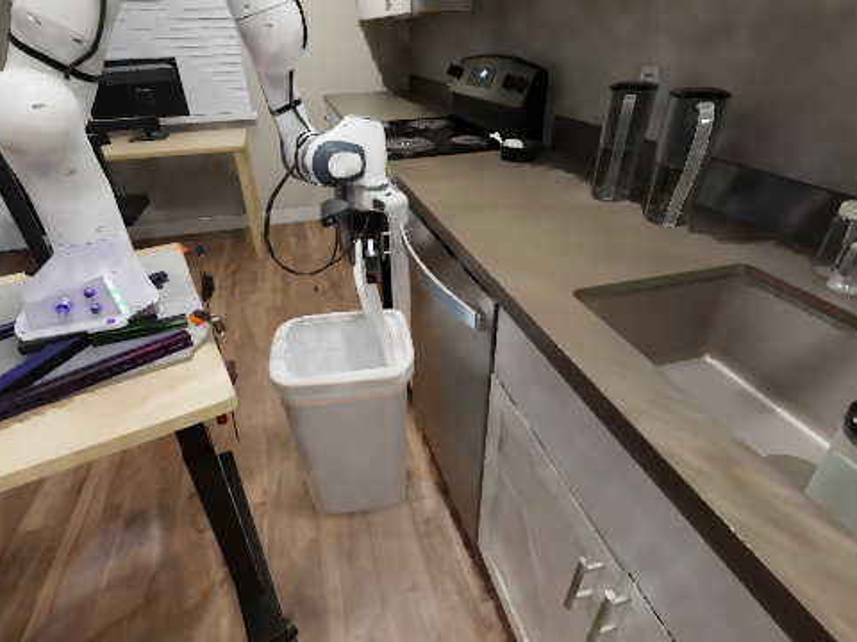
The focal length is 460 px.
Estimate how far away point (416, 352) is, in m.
1.543
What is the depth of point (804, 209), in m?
0.901
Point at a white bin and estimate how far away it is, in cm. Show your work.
Pixel: (334, 414)
Edge pixels: (282, 405), (414, 359)
Size in the image = √((414 − 282)² + (405 − 359)²) = 140 px
True size ≈ 35.8 cm
Depth = focal length × true size / size in the image = 460 × 35.8 / 140 = 117.6 cm
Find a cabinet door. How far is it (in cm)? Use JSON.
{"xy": [556, 555], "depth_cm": 79.7}
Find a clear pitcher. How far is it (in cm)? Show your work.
Pixel: (691, 107)
Edge pixels: (657, 146), (708, 163)
Size in the image = √((708 − 657)² + (163 − 146)²) = 54 px
True size ≈ 10.3 cm
Depth = focal length × true size / size in the image = 460 × 10.3 / 54 = 87.7 cm
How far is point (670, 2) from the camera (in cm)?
114.7
